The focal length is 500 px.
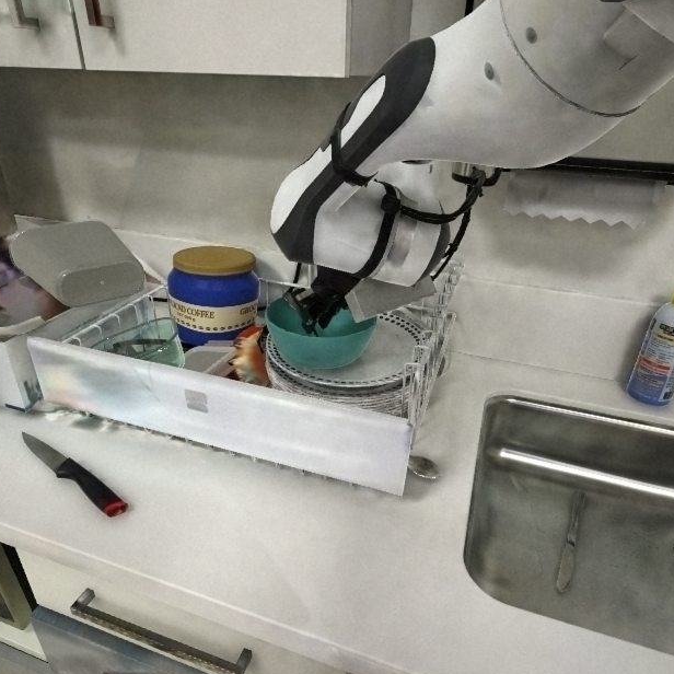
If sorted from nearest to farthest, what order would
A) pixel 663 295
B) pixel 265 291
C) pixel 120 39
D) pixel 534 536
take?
pixel 120 39, pixel 534 536, pixel 663 295, pixel 265 291

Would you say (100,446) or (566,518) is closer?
(100,446)

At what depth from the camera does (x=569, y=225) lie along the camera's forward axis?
0.84 m

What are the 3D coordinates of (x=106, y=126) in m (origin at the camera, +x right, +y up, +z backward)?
(-0.471, 0.430, -1.034)

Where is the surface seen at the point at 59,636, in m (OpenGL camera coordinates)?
(-0.385, -0.415, -0.689)

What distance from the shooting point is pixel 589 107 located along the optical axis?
11.12 inches

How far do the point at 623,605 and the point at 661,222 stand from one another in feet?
1.85

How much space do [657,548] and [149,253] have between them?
3.596 ft

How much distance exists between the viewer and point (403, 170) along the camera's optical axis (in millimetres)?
509

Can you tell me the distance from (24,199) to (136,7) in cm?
79.2

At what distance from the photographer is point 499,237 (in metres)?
0.88

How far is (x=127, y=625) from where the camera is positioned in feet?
1.94

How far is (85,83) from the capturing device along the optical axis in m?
1.01

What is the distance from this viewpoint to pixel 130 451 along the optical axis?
703 mm

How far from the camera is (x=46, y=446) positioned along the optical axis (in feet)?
2.28

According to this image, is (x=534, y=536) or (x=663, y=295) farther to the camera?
(x=663, y=295)

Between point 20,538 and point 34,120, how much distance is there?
90.4cm
